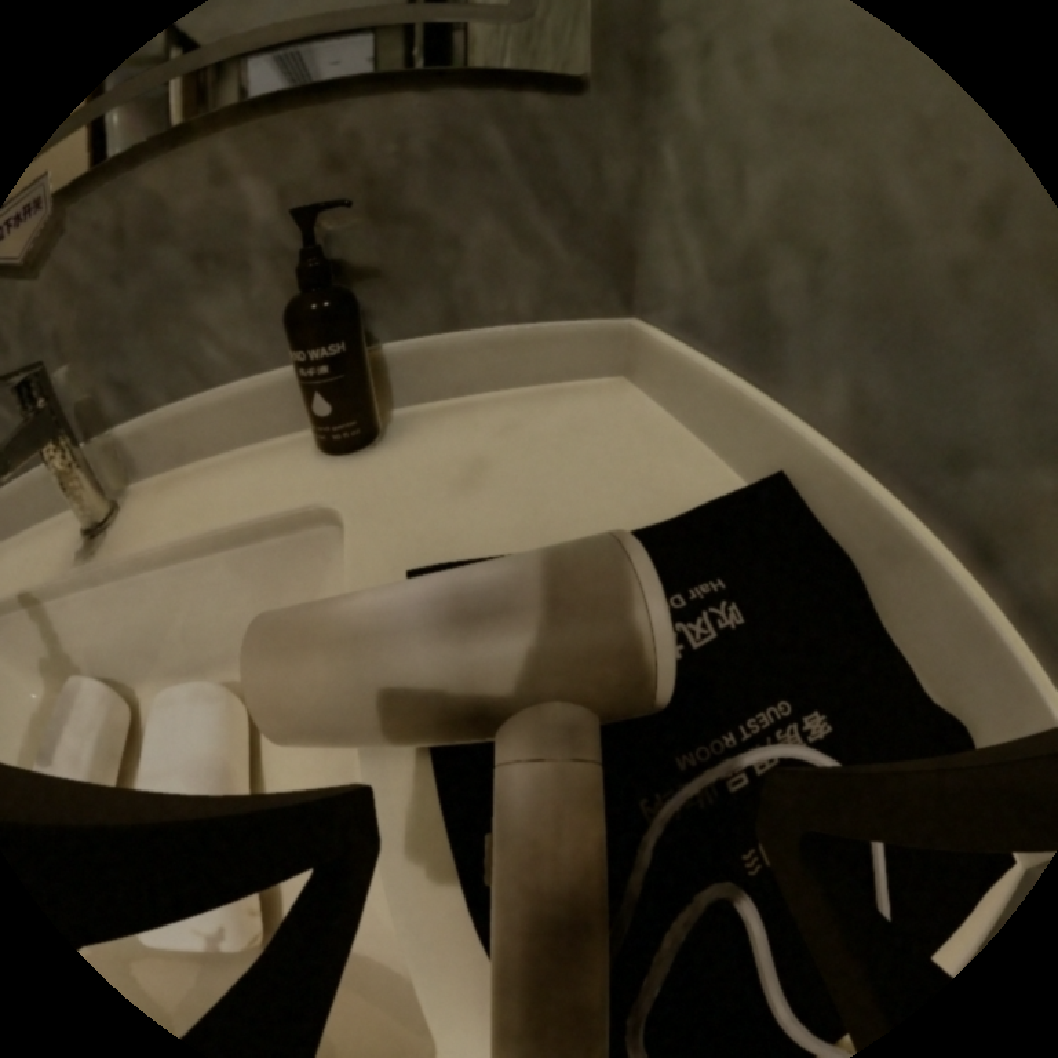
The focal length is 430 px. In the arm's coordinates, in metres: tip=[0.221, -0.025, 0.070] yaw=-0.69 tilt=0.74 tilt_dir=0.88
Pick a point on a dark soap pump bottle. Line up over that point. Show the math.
Dark soap pump bottle: at (343, 423)
Spot straight below the gripper: (558, 847)
Gap right in the picture ≈ -0.148 m
Gap up in the picture ≈ 0.260 m
Picture right, in the arm's axes = (cos(yaw), sin(yaw)) = (cos(-0.69), sin(-0.69)) = (0.771, -0.637)
Picture up, in the arm's axes = (-sin(yaw), cos(yaw)) = (0.637, 0.771)
Move = gap right * picture right + gap up * picture up = -0.148 * (0.771, -0.637) + 0.260 * (0.637, 0.771) = (0.052, 0.295) m
Target = tip + move = (0.221, -0.025) + (0.052, 0.295) = (0.273, 0.270) m
Length of the move = sqrt(0.052^2 + 0.295^2) = 0.300 m
Lined up before the move (within 0.02 m)? 0.300 >= 0.02, so no
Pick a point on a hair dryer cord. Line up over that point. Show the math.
Hair dryer cord: at (661, 969)
Spot straight below the gripper: (558, 847)
Gap right in the picture ≈ 0.031 m
Gap up in the picture ≈ -0.044 m
Picture right, in the arm's axes = (cos(yaw), sin(yaw)) = (cos(-0.69), sin(-0.69)) = (0.771, -0.637)
Picture up, in the arm's axes = (-sin(yaw), cos(yaw)) = (0.637, 0.771)
Move = gap right * picture right + gap up * picture up = 0.031 * (0.771, -0.637) + (-0.044) * (0.637, 0.771) = (-0.004, -0.054) m
Target = tip + move = (0.221, -0.025) + (-0.004, -0.054) = (0.217, -0.079) m
Length of the move = sqrt((-0.004)^2 + (-0.054)^2) = 0.054 m
Lined up before the move (within 0.02 m)? 0.054 >= 0.02, so no
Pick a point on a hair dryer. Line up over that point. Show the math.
Hair dryer: at (590, 631)
Spot straight below the gripper: (558, 847)
Gap right in the picture ≈ 0.010 m
Gap up in the picture ≈ 0.059 m
Picture right, in the arm's axes = (cos(yaw), sin(yaw)) = (cos(-0.69), sin(-0.69)) = (0.771, -0.637)
Picture up, in the arm's axes = (-sin(yaw), cos(yaw)) = (0.637, 0.771)
Move = gap right * picture right + gap up * picture up = 0.010 * (0.771, -0.637) + 0.059 * (0.637, 0.771) = (0.045, 0.039) m
Target = tip + move = (0.221, -0.025) + (0.045, 0.039) = (0.266, 0.014) m
Length of the move = sqrt(0.045^2 + 0.039^2) = 0.060 m
Lined up before the move (within 0.02 m)? 0.060 >= 0.02, so no
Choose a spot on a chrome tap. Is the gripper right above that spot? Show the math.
Chrome tap: at (88, 511)
Spot straight below the gripper: (558, 847)
Gap right in the picture ≈ -0.404 m
Gap up in the picture ≈ 0.172 m
Picture right, in the arm's axes = (cos(yaw), sin(yaw)) = (cos(-0.69), sin(-0.69)) = (0.771, -0.637)
Picture up, in the arm's axes = (-sin(yaw), cos(yaw)) = (0.637, 0.771)
Move = gap right * picture right + gap up * picture up = -0.404 * (0.771, -0.637) + 0.172 * (0.637, 0.771) = (-0.202, 0.390) m
Target = tip + move = (0.221, -0.025) + (-0.202, 0.390) = (0.019, 0.365) m
Length of the move = sqrt((-0.202)^2 + 0.390^2) = 0.439 m
Lined up (within 0.02 m)? 0.439 >= 0.02, so no
